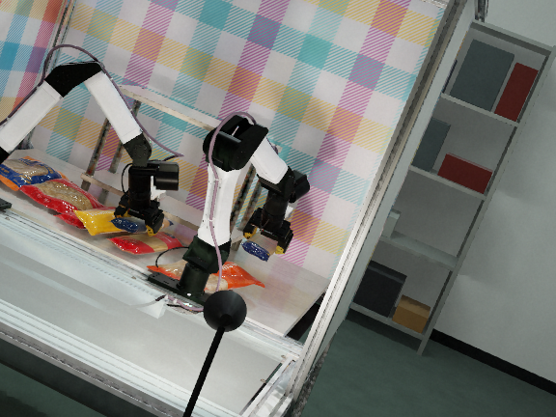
Of the two, the spot at (217, 316) and the red pasta bag at (66, 190), which one is farther back?
the red pasta bag at (66, 190)

So how far away from us is the red spaghetti bag at (143, 245) in this picture? No need to be exact. Don't use digits.
two hundred twenty-eight centimetres

Quick one: depth of the spot at (78, 64)? No need to be exact. Don't use digits.
two hundred ten centimetres

the depth at the spot at (384, 167)? No need to be exact. Don't use digits.
one hundred sixty-nine centimetres

I want to know how far the spot at (77, 94) is from the camera. No need to be exact. Don't use digits.
two hundred ninety-four centimetres

